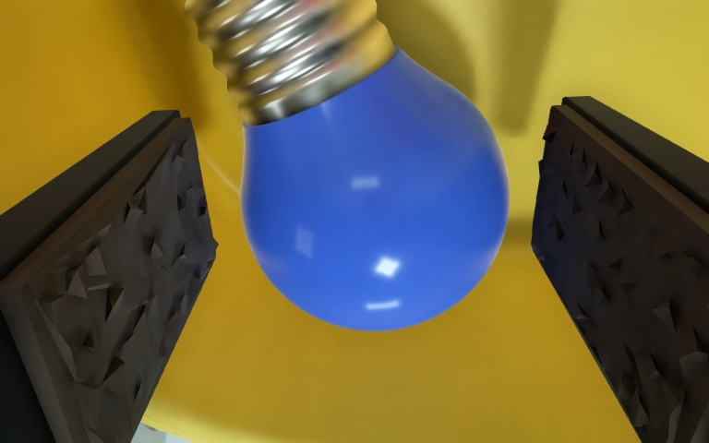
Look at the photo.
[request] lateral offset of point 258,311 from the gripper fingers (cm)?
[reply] 2.3 cm left
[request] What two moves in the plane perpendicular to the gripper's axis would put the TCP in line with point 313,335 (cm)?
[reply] 1.1 cm left, then 3.9 cm down
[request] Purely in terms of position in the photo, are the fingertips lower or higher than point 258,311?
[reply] higher
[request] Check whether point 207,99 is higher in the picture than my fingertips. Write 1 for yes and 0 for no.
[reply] 1
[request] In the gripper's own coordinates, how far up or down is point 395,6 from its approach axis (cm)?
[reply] 2.5 cm up
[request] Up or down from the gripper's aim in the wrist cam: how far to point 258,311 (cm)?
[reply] 3.3 cm down
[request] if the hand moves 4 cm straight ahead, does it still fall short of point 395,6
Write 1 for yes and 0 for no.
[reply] 0
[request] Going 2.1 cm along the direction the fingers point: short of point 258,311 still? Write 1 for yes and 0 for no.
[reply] 0
